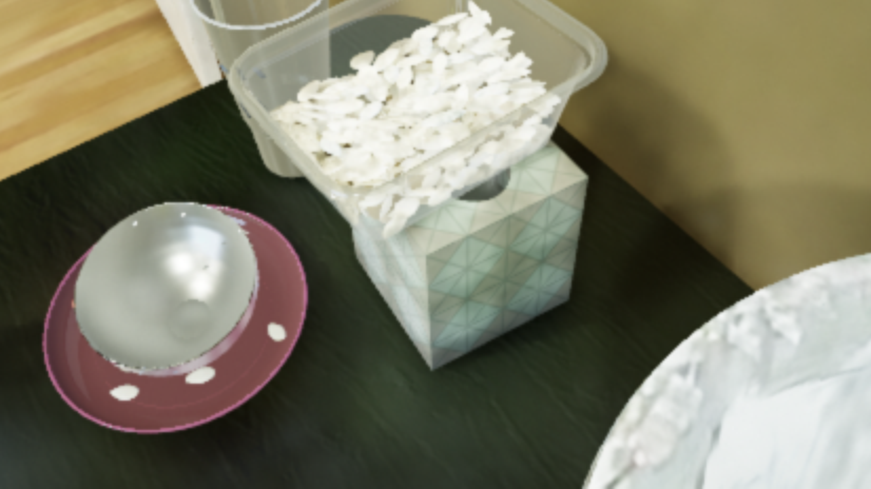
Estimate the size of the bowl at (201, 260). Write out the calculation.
Real size: about 12.1 cm
Opposite edges: (76, 288), (257, 288)
Apparent size = 257 - 76 = 181 px
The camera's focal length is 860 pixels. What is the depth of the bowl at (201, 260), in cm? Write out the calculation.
Depth = focal length * real size / apparent size = 860 * 12.1 / 181 = 57.5 cm
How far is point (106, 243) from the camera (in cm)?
59.3
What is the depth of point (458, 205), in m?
0.499
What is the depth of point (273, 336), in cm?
59.5
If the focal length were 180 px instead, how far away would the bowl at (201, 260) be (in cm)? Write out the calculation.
Depth = focal length * real size / apparent size = 180 * 12.1 / 181 = 12.0 cm
